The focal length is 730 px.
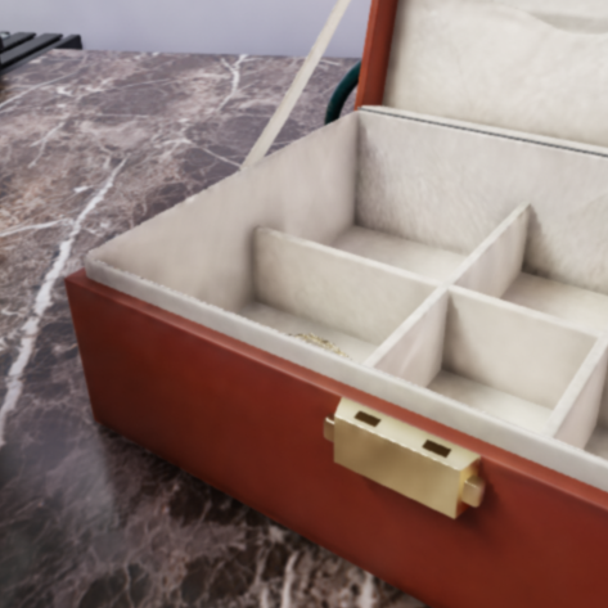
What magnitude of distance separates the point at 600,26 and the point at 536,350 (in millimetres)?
146

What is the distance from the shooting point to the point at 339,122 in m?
0.315

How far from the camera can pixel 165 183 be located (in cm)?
41.9

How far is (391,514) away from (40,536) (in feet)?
0.336

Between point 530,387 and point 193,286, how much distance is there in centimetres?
12.2

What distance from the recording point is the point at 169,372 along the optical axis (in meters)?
0.209

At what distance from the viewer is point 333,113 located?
0.388 meters

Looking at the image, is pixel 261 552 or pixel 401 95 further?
pixel 401 95

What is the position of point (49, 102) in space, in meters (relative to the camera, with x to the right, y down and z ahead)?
(-0.197, -0.156, 0.552)

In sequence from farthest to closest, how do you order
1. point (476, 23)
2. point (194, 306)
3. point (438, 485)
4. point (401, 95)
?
1. point (401, 95)
2. point (476, 23)
3. point (194, 306)
4. point (438, 485)

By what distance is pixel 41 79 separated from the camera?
23.86 inches

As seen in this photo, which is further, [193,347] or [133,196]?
[133,196]

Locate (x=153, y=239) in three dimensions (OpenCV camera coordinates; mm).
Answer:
(-50, -21, 238)

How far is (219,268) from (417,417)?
12.9 cm

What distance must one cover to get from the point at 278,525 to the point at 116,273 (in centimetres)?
8.7

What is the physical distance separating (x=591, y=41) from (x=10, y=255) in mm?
278

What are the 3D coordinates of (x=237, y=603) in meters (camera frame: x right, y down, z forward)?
(-0.017, 0.078, 0.192)

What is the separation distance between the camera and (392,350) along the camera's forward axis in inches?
8.58

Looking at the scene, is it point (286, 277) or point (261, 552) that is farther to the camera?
point (286, 277)

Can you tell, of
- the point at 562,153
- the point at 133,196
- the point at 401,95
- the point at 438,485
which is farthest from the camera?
the point at 133,196

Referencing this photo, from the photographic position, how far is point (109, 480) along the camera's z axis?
8.99 inches

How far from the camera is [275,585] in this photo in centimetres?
19.7

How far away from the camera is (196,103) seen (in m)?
0.544
